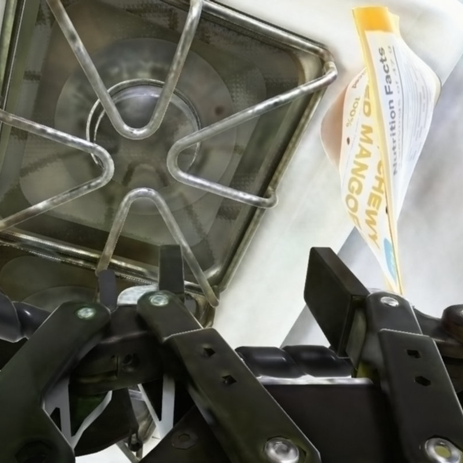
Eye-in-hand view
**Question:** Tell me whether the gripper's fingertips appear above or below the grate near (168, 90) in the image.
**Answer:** In the image, the gripper's fingertips are below the grate near (168, 90).

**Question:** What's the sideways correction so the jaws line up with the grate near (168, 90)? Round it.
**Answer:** About 2 centimeters left, I think.

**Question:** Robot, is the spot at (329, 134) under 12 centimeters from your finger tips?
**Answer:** No.

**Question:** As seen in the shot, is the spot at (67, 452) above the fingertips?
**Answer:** No.

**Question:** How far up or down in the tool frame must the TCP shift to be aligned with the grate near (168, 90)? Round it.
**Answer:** It's 5 centimeters up.

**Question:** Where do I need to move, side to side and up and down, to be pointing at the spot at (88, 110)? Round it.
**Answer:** I'd say 8 centimeters left and 3 centimeters up.

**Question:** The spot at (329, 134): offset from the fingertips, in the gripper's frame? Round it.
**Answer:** Go 8 centimeters right, 2 centimeters up and 14 centimeters forward.

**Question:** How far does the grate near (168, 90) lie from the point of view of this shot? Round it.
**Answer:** Close to 30 centimeters.

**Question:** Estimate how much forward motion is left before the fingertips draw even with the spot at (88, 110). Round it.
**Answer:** Roughly 22 centimeters ahead of the tips.

